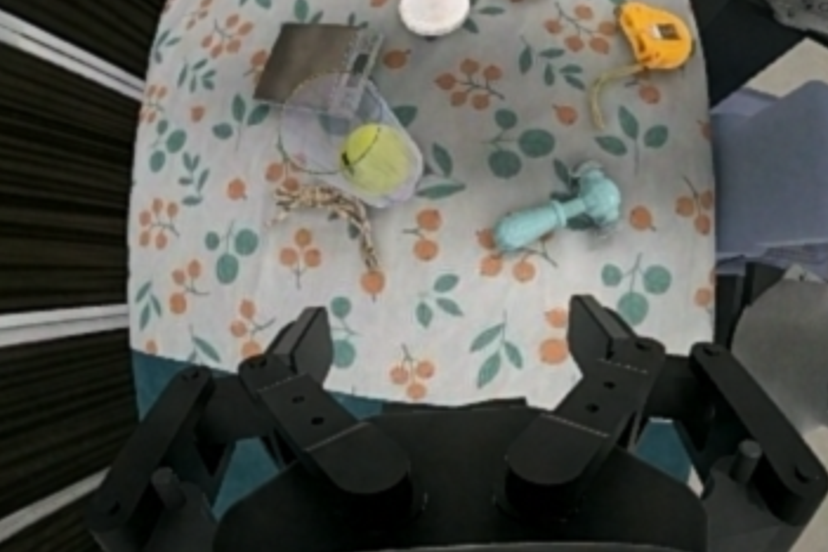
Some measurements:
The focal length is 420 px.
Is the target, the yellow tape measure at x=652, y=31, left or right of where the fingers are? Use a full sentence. Relative to my fingers, the yellow tape measure at x=652, y=31 is on my right.
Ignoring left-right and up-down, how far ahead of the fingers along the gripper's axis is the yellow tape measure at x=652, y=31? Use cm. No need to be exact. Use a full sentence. The axial distance from the jaws to the yellow tape measure at x=652, y=31 is 27 centimeters.
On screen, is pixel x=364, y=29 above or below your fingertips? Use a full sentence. Pixel x=364, y=29 appears above the fingertips in the image.
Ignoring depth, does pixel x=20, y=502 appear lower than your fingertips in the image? Yep.
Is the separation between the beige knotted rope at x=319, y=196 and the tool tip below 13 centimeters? nope
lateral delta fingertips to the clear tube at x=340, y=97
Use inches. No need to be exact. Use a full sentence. The TCP must translate sideways to align with the clear tube at x=340, y=97, by 3 inches left.
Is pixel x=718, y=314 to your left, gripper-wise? nope
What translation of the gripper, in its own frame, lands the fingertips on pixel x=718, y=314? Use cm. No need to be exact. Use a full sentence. The TCP reaches pixel x=718, y=314 after a tool-frame translation of 31 centimeters right, 10 centimeters down and 23 centimeters forward.
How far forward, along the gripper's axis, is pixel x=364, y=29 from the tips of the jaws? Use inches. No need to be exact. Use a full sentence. In the pointing direction, the distance still to close between the jaws and pixel x=364, y=29 is 13 inches.
